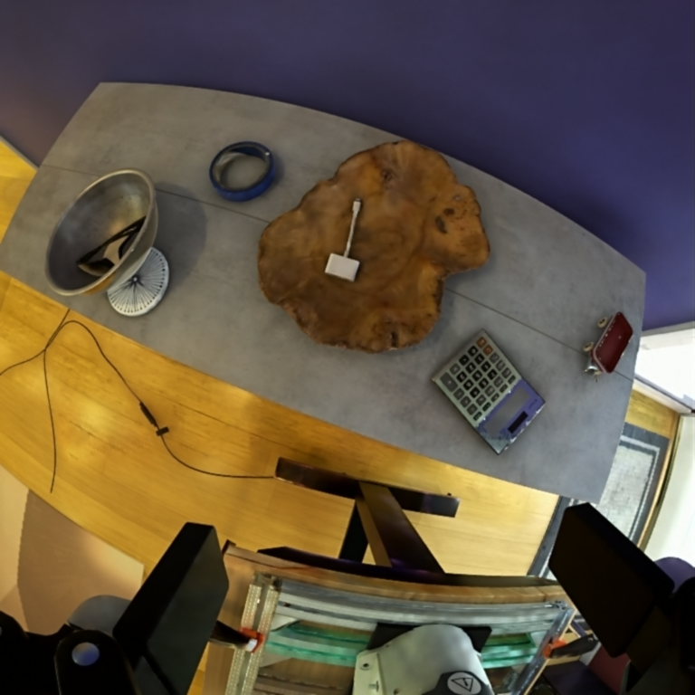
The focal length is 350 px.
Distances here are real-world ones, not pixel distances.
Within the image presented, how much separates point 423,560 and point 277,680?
0.329 meters

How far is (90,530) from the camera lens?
106.3 centimetres

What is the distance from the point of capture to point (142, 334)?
0.426m

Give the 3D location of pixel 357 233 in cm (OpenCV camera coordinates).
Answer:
(1.4, -15.1, 44.8)

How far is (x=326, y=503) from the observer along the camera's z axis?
3.770 ft

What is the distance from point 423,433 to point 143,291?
0.426 m

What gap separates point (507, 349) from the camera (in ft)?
1.502

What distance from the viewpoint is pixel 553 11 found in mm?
194

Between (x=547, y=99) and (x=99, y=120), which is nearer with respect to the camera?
(x=547, y=99)

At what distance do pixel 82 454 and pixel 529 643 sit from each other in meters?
1.567

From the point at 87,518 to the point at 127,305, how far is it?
4.236 feet

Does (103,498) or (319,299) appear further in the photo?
(103,498)

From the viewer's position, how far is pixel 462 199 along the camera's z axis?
42.7cm

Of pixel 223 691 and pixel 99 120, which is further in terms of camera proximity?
pixel 99 120

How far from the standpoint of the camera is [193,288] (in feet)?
1.433

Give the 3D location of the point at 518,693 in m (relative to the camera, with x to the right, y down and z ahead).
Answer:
(0.301, 0.610, 0.343)

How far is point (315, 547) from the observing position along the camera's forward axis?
1.128m
